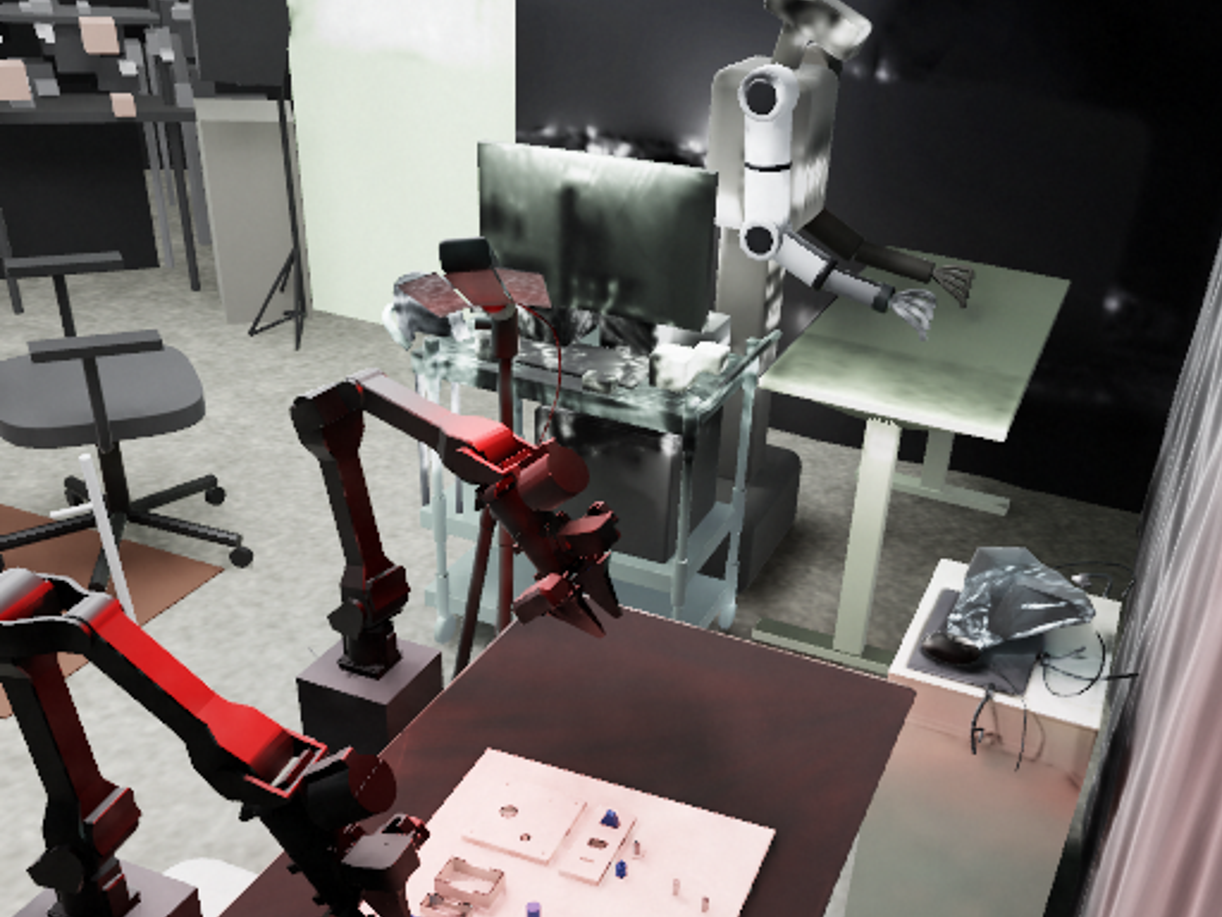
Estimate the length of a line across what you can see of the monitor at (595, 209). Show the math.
True size ≈ 33.2 cm
Edges: (582, 310), (603, 155)
Size in pixels = √((603 − 582)² + (310 − 155)²) = 156 px
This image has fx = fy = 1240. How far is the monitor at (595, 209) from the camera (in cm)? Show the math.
Depth = focal length × true size ÷ size in pixels = 1240 × 33.2 ÷ 156 = 263.9 cm
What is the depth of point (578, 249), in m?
2.639
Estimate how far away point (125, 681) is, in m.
1.112
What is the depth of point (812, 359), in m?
2.905
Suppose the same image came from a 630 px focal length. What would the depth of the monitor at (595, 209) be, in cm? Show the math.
Depth = focal length × true size ÷ size in pixels = 630 × 33.2 ÷ 156 = 134.1 cm
